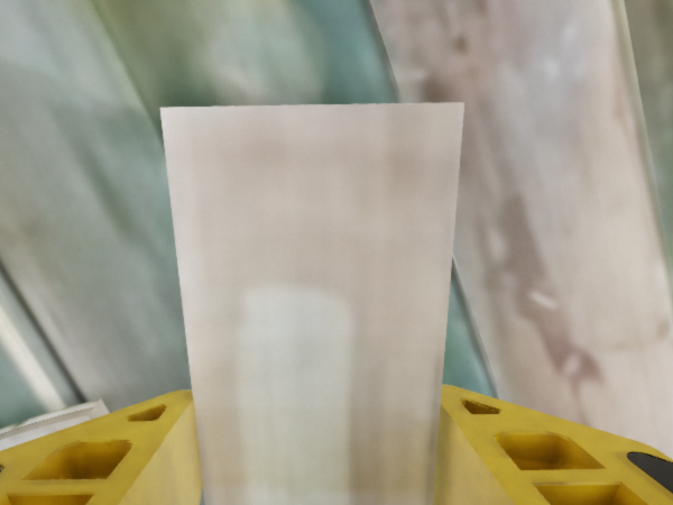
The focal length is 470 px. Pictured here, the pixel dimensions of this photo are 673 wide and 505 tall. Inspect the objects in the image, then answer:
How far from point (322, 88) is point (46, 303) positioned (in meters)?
0.084

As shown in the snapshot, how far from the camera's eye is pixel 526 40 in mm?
102

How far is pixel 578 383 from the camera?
0.125 metres

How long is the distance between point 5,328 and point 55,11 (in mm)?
77

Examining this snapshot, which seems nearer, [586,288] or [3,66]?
[3,66]

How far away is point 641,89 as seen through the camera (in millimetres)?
110

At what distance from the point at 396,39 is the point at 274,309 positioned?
0.213 feet

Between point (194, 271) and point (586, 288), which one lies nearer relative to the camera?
point (194, 271)

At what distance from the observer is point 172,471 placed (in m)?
0.073

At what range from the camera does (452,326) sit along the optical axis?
0.122 m

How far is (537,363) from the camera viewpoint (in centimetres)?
12.4

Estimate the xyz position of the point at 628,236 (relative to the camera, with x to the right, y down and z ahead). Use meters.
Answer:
(0.070, -0.004, 0.117)

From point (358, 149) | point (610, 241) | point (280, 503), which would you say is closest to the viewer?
point (358, 149)

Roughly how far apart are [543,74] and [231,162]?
7.3 cm

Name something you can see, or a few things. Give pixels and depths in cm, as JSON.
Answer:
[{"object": "bamboo scrap", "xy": [362, 273], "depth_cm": 7.4}]

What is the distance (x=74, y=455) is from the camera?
0.069m

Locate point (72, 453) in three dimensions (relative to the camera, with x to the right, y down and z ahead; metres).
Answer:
(-0.040, 0.030, 0.069)

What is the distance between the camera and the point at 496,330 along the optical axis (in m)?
0.122
